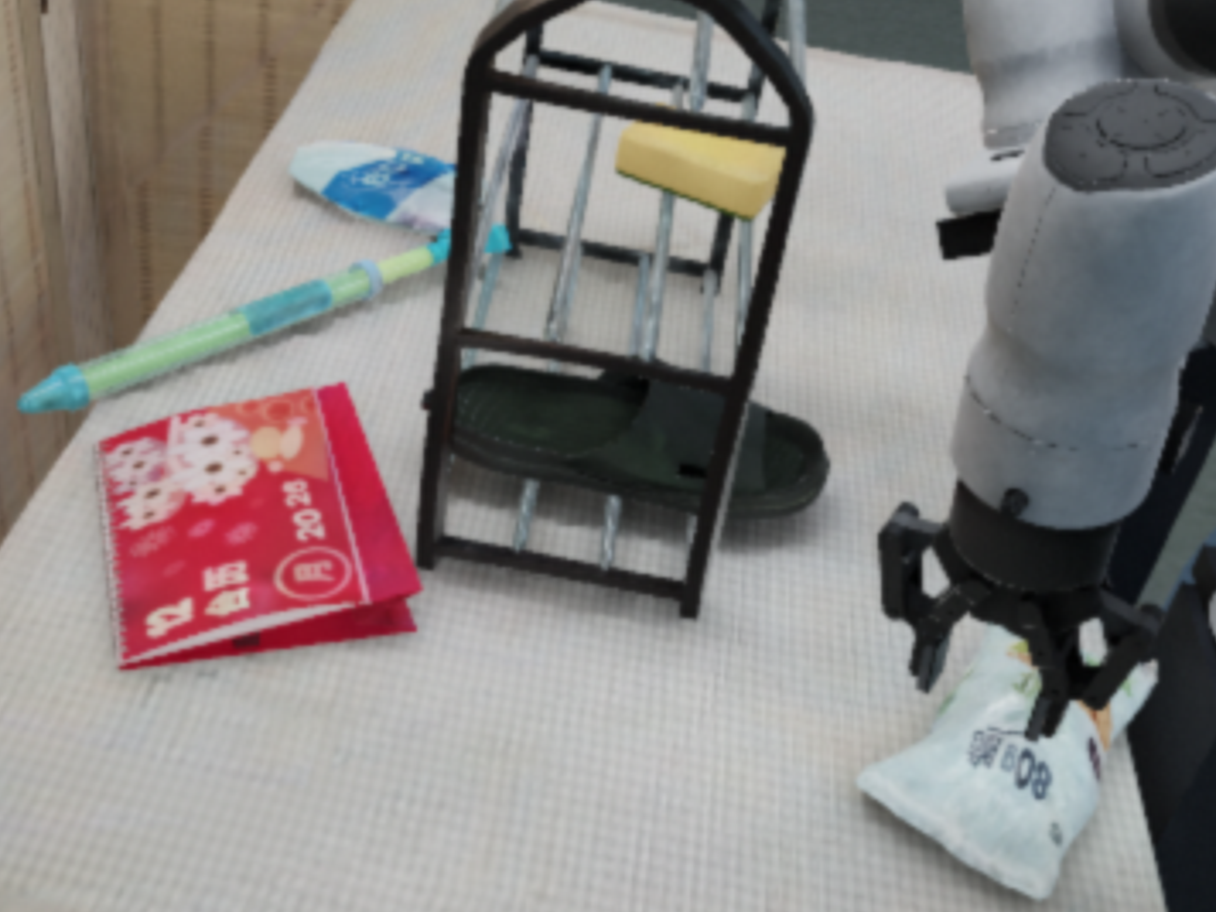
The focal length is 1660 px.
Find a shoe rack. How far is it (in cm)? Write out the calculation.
Pixel: (456, 302)
Edge pixels: (458, 147), (795, 210)
Size in the image = √((795 - 458)² + (210 - 147)²) = 343 px
Actual size ≈ 18.3 cm
Depth = focal length × actual size / size in the image = 1660 × 18.3 / 343 = 88.6 cm
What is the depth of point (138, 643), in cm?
96.3
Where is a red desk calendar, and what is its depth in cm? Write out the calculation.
Pixel: (268, 561)
Edge pixels: (102, 544), (392, 505)
Size in the image = √((392 - 102)² + (544 - 505)²) = 293 px
Actual size ≈ 18.1 cm
Depth = focal length × actual size / size in the image = 1660 × 18.1 / 293 = 102.5 cm
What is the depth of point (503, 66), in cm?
170.7
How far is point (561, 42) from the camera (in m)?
1.78
